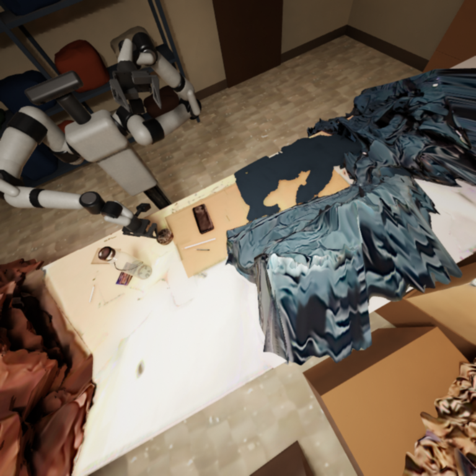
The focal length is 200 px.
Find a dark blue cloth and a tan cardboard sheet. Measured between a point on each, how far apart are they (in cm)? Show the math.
Dark blue cloth: at (274, 168), depth ≈ 107.2 cm
Tan cardboard sheet: at (227, 202), depth ≈ 105.5 cm
Offset in the image plane ≈ 31.6 cm
Depth offset = 107.2 - 105.5 = 1.7 cm
Straight-line distance = sqrt(offset in the image plane^2 + depth offset^2) = sqrt(31.6^2 + 1.7^2) = 31.6 cm
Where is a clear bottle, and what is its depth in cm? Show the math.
Pixel: (121, 262)
Opposite edges: (126, 273), (134, 257)
Apparent span = sqrt((134 - 126)^2 + (273 - 257)^2) = 18 px
Physical span ≈ 7.2 cm
Depth = focal length * physical span / apparent span = 200 * 7.2 / 18 = 80.0 cm
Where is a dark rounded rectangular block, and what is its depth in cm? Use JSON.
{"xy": [203, 219], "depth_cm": 101.3}
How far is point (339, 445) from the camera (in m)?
1.243
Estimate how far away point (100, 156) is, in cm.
85.3
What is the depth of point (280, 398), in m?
1.384
